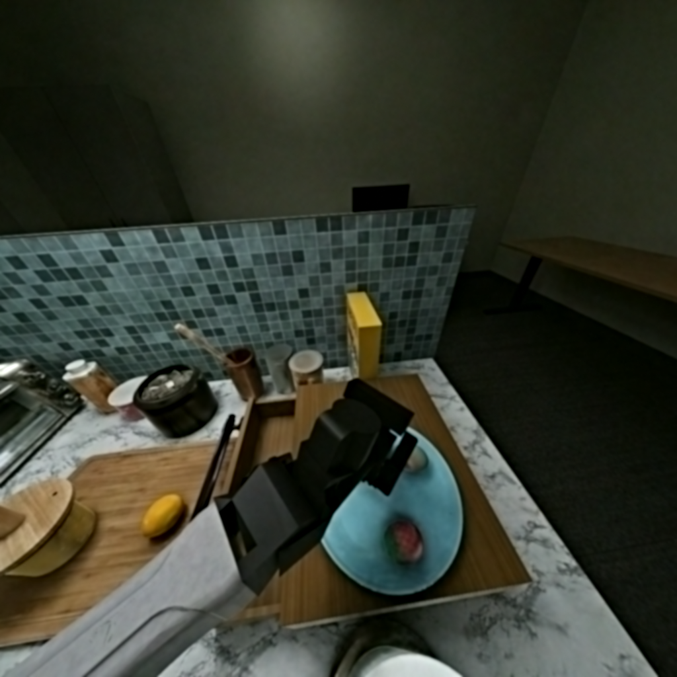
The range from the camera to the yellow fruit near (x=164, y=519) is 41.2 cm.
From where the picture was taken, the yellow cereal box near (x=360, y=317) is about 53.6 cm away.
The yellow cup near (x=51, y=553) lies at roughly 37.6 cm from the camera.
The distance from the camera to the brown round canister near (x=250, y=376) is 64.7 cm.
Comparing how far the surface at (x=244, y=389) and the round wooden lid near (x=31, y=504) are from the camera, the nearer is the round wooden lid near (x=31, y=504).
